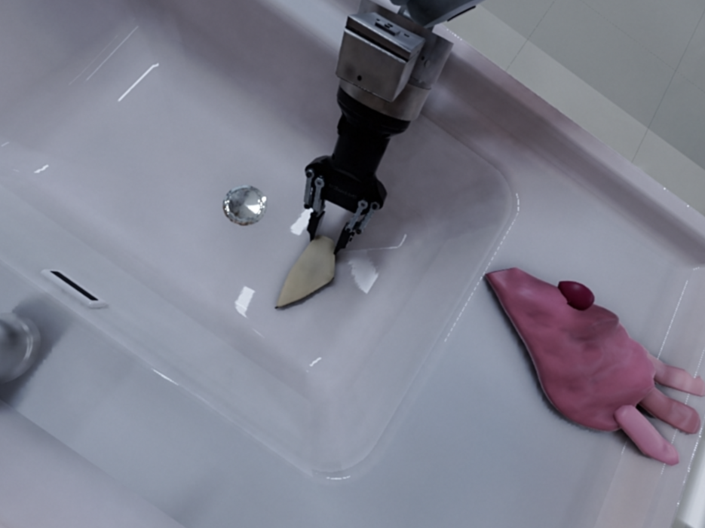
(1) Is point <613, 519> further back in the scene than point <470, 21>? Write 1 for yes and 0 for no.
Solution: 0
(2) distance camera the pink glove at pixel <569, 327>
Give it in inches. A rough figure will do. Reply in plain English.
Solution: That's 8 inches.
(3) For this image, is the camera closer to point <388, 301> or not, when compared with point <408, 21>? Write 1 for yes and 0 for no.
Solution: 0
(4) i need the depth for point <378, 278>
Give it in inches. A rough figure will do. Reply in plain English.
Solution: The camera is 14 inches from point <378, 278>.
